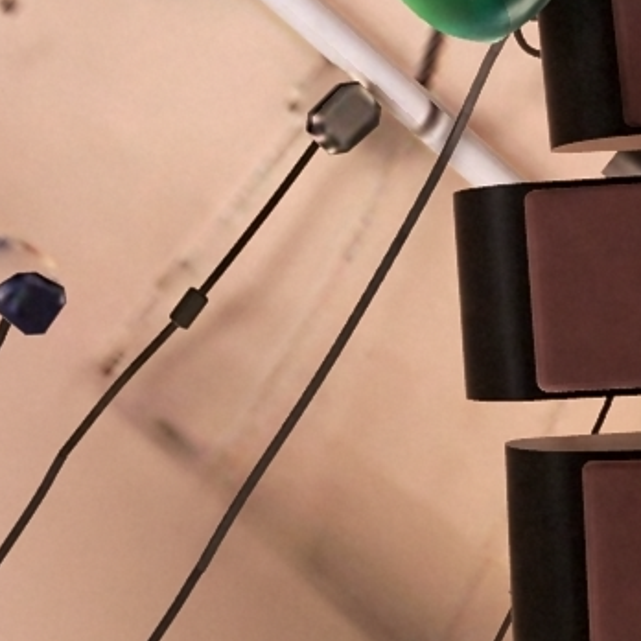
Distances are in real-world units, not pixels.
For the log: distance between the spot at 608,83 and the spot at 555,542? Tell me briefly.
Around 57 mm.
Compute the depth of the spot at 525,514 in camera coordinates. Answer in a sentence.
I'd estimate 116 mm.
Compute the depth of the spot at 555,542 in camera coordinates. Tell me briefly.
114 mm.
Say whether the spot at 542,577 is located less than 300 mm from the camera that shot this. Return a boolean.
True
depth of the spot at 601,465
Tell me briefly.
Estimated at 111 mm.
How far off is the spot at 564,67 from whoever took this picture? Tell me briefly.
About 127 mm.
